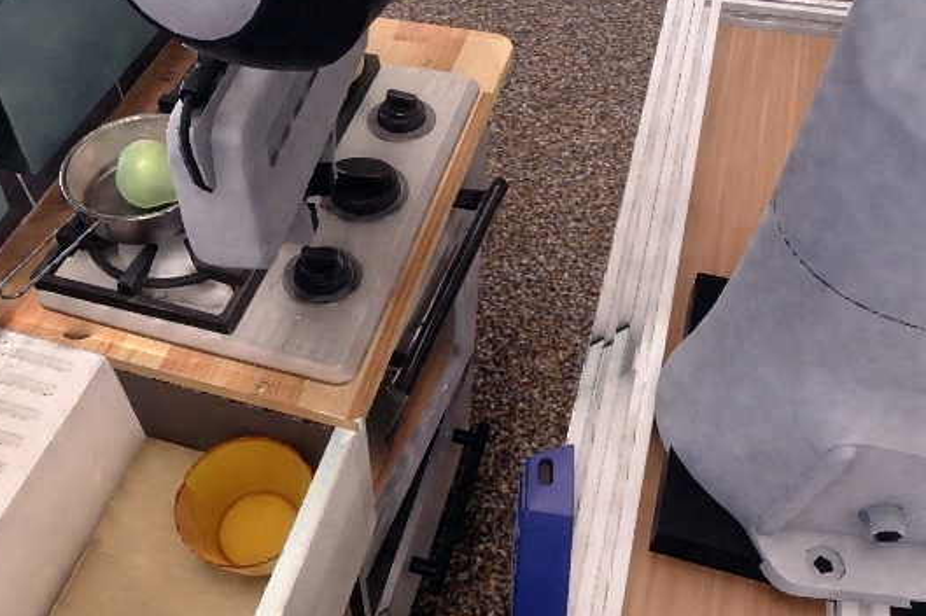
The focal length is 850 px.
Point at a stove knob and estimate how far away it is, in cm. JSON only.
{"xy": [324, 273], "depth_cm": 50.8}
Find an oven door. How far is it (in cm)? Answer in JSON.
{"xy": [438, 480], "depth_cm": 89.6}
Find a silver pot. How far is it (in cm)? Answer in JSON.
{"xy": [98, 202], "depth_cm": 54.9}
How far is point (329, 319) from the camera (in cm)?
50.5
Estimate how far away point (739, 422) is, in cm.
37.7
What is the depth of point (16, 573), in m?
0.48
